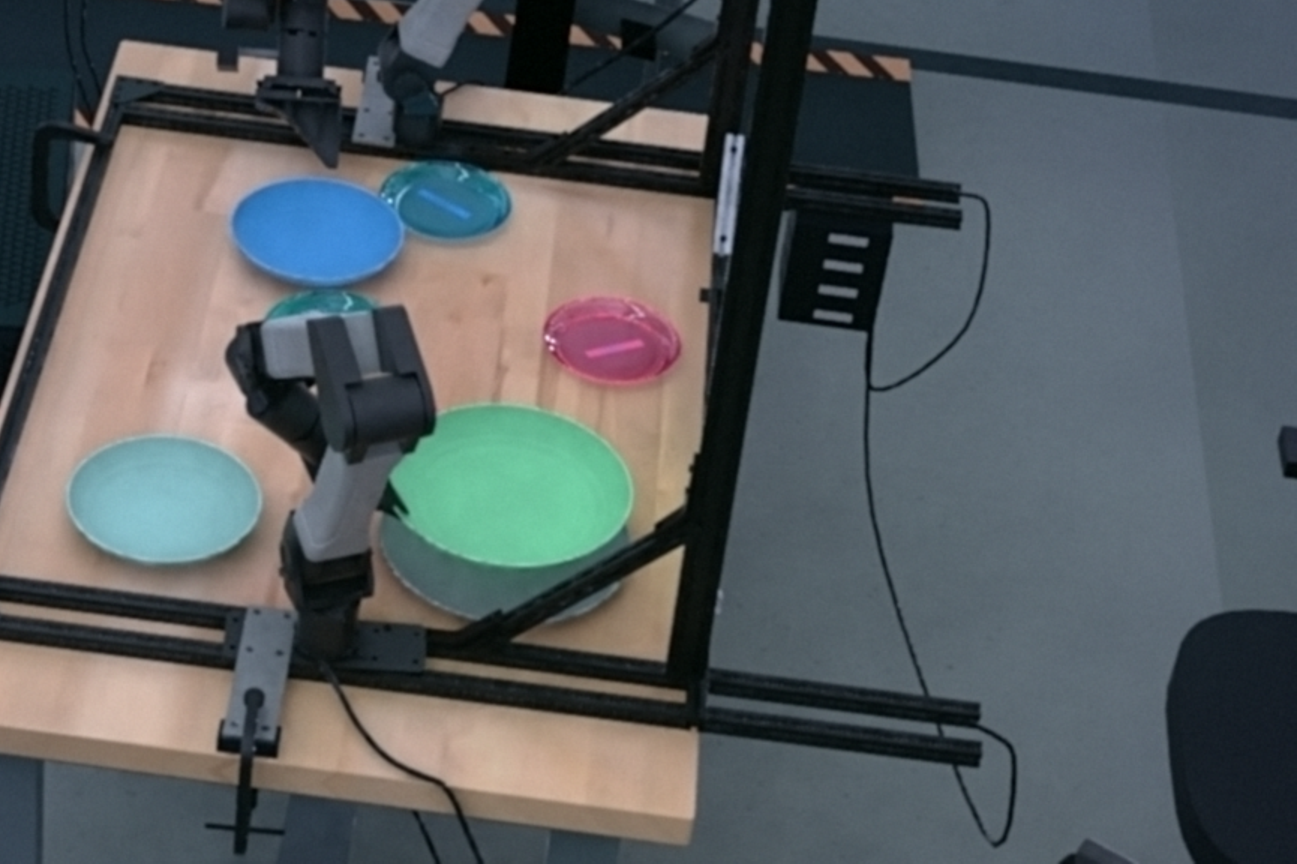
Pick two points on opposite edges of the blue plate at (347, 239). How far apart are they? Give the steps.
True size ≈ 19.8 cm
Edge pixels: (231, 231), (402, 231)
Size in pixels = 402 - 231 = 171 px
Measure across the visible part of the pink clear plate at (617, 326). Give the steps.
True size ≈ 15.7 cm
Edge pixels: (543, 340), (680, 340)
Size in pixels = 680 - 543 = 137 px
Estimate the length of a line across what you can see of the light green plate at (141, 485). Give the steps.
True size ≈ 19.9 cm
Edge pixels: (66, 501), (260, 501)
Size in pixels = 260 - 66 = 194 px
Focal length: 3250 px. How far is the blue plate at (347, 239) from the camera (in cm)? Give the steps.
Depth = focal length × true size / size in pixels = 3250 × 19.8 / 171 = 376.3 cm
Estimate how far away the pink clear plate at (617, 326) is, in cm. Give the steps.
Depth = focal length × true size / size in pixels = 3250 × 15.7 / 137 = 372.4 cm
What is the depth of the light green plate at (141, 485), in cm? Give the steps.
Depth = focal length × true size / size in pixels = 3250 × 19.9 / 194 = 333.4 cm
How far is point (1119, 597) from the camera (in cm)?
469.4
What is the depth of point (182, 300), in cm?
365.3
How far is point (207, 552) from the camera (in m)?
3.309
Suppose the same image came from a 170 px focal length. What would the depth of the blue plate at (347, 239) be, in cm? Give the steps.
Depth = focal length × true size / size in pixels = 170 × 19.8 / 171 = 19.7 cm
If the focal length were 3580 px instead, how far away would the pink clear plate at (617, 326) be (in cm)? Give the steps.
Depth = focal length × true size / size in pixels = 3580 × 15.7 / 137 = 410.3 cm
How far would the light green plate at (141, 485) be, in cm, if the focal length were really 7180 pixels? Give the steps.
Depth = focal length × true size / size in pixels = 7180 × 19.9 / 194 = 736.5 cm
